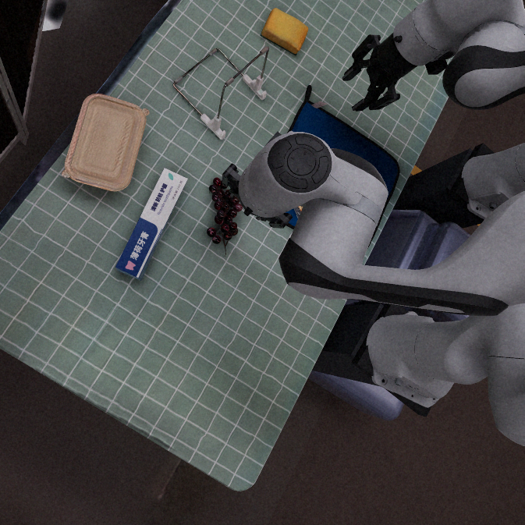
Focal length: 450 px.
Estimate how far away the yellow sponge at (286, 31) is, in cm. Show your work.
True size ~ 10.1 cm
Opposite edges: (266, 21), (304, 41)
Apparent size = sqrt((304 - 266)**2 + (41 - 21)**2) = 43 px
Depth = focal length * true size / apparent size = 450 * 10.1 / 43 = 105.7 cm
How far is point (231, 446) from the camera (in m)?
0.897
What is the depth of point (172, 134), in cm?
96.7
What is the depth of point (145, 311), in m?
0.894
